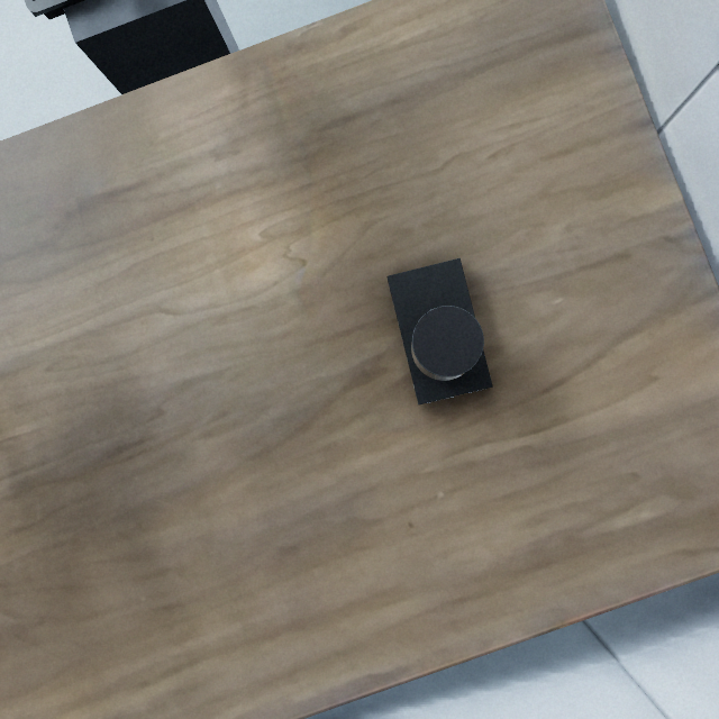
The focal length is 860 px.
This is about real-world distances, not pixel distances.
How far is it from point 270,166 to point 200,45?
11.07 inches

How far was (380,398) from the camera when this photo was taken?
0.770 metres

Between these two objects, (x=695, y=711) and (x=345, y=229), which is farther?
(x=345, y=229)

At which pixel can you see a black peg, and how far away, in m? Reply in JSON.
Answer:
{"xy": [424, 298], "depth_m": 0.744}

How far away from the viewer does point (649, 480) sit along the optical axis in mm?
753

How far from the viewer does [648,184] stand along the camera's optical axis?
2.522 feet

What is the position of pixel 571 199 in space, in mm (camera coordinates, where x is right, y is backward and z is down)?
(191, -772, -144)

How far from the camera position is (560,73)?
0.779 metres

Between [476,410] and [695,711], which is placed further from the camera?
[476,410]

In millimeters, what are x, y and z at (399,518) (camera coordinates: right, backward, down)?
(36, -763, 142)

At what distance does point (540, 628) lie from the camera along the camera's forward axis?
0.750m

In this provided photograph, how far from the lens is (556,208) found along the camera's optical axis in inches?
30.39

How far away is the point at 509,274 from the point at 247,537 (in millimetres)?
334

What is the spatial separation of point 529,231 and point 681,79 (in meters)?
0.175

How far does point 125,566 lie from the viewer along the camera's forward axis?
2.537 feet

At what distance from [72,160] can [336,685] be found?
537 mm

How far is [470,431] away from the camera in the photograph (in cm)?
76.4
